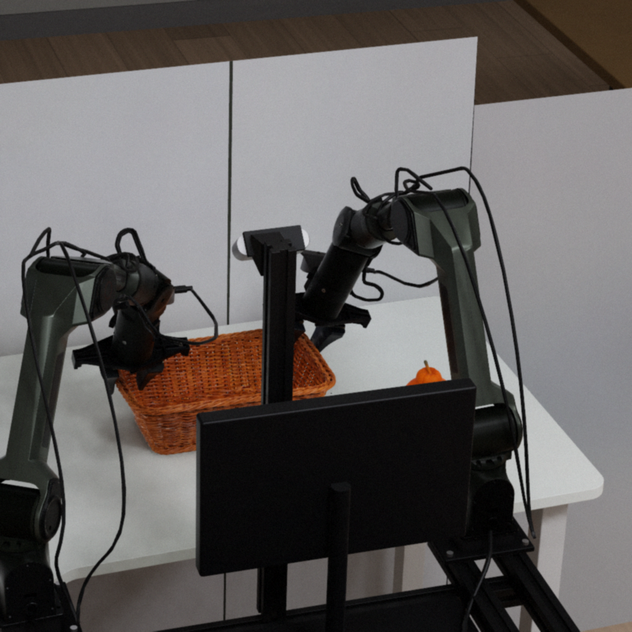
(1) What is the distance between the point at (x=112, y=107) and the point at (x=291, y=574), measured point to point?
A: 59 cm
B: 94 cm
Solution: B
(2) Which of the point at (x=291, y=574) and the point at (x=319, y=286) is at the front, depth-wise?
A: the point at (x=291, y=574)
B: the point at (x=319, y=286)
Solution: B
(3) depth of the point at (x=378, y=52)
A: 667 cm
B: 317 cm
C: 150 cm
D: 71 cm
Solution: B
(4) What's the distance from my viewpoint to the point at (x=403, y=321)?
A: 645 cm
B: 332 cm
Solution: B
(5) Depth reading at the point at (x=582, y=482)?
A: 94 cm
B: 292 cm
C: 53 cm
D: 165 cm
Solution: B
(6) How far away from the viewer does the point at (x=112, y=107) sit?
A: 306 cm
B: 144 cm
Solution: A
